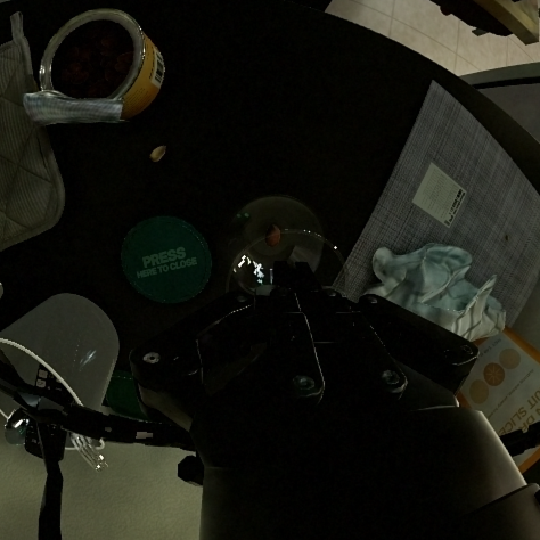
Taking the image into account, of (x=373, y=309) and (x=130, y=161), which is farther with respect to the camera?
(x=130, y=161)

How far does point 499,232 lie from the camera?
289 millimetres

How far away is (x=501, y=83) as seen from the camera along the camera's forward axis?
47.4 cm

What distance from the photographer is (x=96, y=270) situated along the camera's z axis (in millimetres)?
261

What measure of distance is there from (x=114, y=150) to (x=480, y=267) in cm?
41.6

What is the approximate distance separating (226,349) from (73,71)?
8.96 inches

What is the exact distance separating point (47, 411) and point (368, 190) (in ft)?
0.91

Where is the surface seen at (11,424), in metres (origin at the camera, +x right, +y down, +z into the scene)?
(-0.249, 0.156, 0.183)

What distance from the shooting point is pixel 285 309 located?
115mm

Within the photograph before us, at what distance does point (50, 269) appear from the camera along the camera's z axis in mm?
254

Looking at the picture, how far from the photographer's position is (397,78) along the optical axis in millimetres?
218

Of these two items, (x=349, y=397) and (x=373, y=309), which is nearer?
(x=349, y=397)

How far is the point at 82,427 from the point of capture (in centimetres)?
7.1

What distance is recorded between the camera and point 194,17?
0.18 metres

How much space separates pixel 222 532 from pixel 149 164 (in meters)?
0.26

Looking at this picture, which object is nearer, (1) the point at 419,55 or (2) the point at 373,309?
(2) the point at 373,309

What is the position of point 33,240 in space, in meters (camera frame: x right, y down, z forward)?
(-0.246, -0.031, 0.240)
